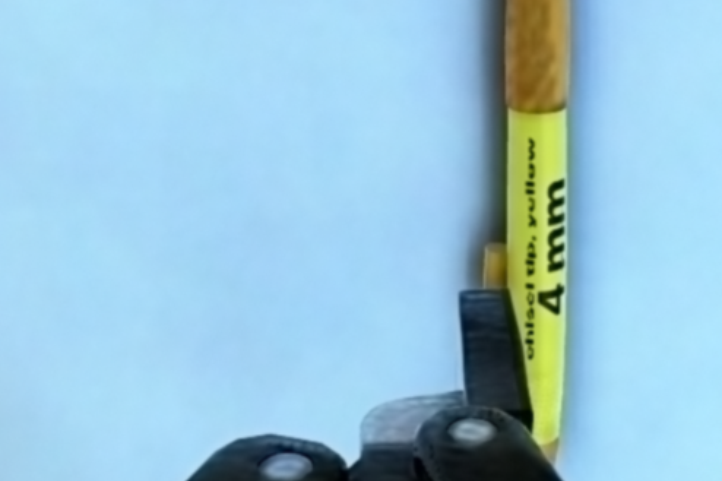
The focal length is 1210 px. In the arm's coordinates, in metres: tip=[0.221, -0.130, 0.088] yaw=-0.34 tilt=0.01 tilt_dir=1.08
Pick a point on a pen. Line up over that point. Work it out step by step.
Pen: pixel (535, 255)
Where the gripper would land: (573, 179)
Offset right in the picture ≈ -0.008 m
Offset up in the picture ≈ -0.011 m
Picture right, in the arm's axes = (cos(yaw), sin(yaw)) = (cos(-0.34), sin(-0.34)) = (0.943, -0.333)
Picture up, in the arm's axes = (-sin(yaw), cos(yaw)) = (0.333, 0.943)
Move = offset right × picture right + offset up × picture up = -0.008 × (0.943, -0.333) + (-0.011) × (0.333, 0.943) = (-0.011, -0.008) m
Target = tip + move = (0.221, -0.130) + (-0.011, -0.008) = (0.210, -0.138) m
Distance to move = √((-0.011)² + (-0.008)²) = 0.014 m
Lined up before the move (within 0.02 m)? 0.014 < 0.02, so yes
